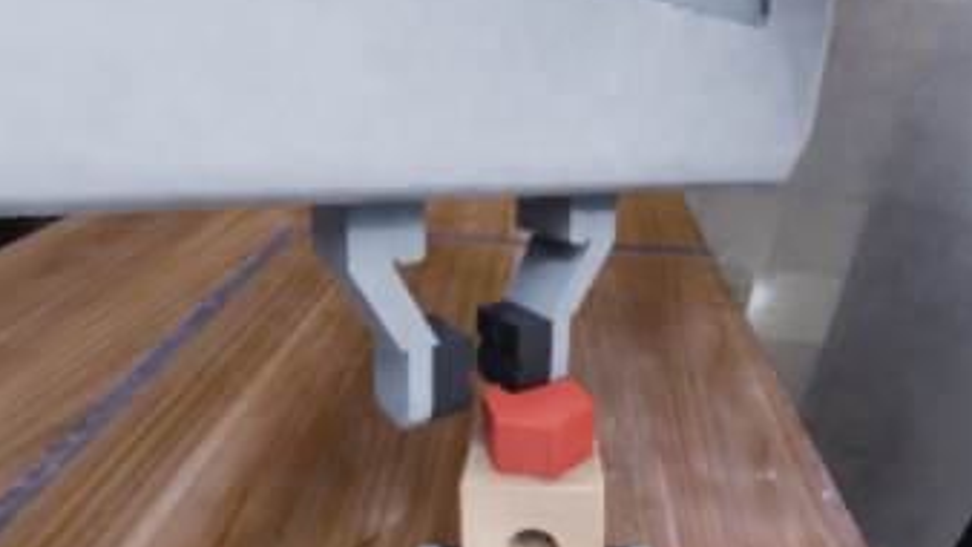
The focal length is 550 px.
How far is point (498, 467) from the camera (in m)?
0.11
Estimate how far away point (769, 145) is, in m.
0.14
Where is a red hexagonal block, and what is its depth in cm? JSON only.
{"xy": [553, 410], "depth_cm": 11.5}
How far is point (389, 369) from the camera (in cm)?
11.0
